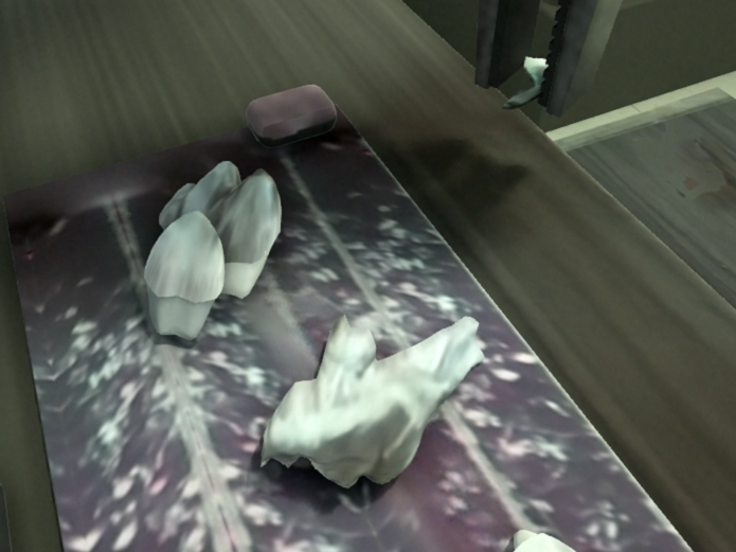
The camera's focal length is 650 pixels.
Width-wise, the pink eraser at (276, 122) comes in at 0.7 inches.
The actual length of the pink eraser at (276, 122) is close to 1.2 inches.
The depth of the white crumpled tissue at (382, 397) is 6.0 inches.
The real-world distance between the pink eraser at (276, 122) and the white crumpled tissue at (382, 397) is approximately 4.3 inches.
